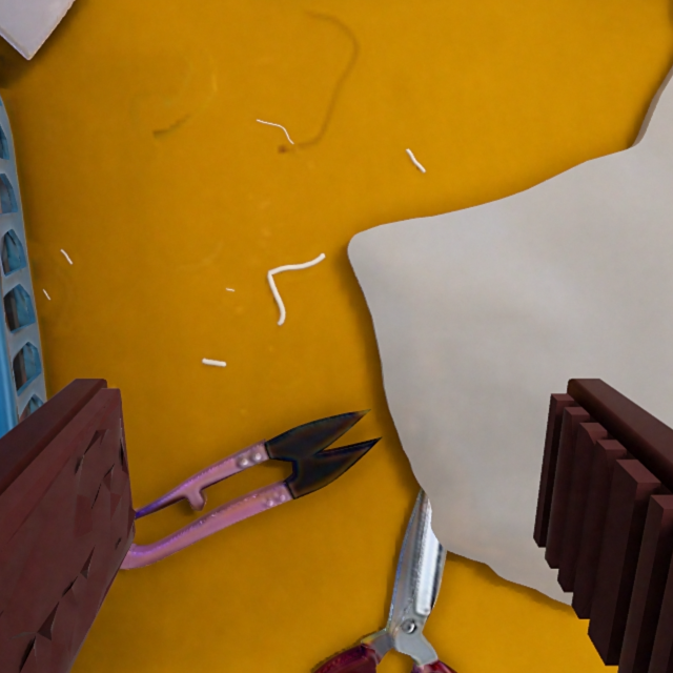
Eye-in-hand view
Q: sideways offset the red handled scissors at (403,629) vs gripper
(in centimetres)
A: 3.0 cm right.
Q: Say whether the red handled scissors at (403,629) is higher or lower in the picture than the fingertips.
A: Lower.
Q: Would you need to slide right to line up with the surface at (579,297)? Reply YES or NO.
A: YES.
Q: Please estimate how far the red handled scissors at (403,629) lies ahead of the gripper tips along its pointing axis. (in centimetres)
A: ~11.8 cm.
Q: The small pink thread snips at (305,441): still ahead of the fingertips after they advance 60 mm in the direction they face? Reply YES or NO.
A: YES.
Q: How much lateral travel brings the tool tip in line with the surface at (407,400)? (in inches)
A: 1.2 in right.
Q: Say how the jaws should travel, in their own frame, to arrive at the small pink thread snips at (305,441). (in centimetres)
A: 0.7 cm left; 6.5 cm down; 13.5 cm forward.
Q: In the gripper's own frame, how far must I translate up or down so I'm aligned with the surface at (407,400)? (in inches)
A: 2.0 in down.
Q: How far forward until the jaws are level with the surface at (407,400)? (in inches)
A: ~5.4 in.
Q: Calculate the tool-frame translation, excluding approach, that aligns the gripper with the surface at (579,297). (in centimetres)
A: 9.4 cm right; 1.2 cm down.
